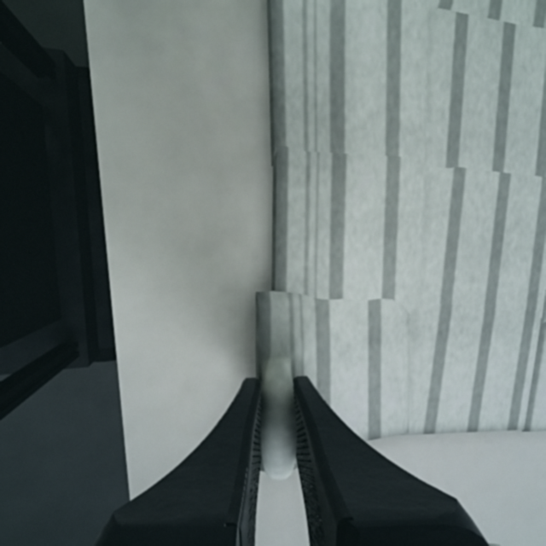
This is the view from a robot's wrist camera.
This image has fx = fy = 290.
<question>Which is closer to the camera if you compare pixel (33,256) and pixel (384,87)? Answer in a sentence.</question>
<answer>That would be pixel (384,87).</answer>
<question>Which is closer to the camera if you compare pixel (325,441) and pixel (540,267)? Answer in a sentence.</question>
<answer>That would be pixel (325,441).</answer>
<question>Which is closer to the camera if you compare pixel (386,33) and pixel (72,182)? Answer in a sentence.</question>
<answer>That would be pixel (386,33).</answer>
